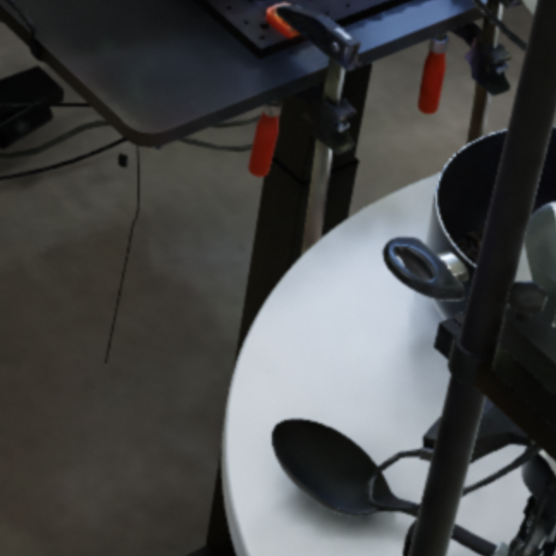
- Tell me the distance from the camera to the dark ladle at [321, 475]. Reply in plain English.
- The depth of the dark ladle at [321, 475] is 223 cm.
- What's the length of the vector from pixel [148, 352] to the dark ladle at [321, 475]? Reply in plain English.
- Pixel [148, 352] and the dark ladle at [321, 475] sit about 117 cm from each other.
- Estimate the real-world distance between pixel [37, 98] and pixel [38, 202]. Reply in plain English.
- In the real scene, pixel [37, 98] and pixel [38, 202] are separated by 15 cm, point to point.
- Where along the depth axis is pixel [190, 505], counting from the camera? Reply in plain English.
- Pixel [190, 505] is at a depth of 319 cm.
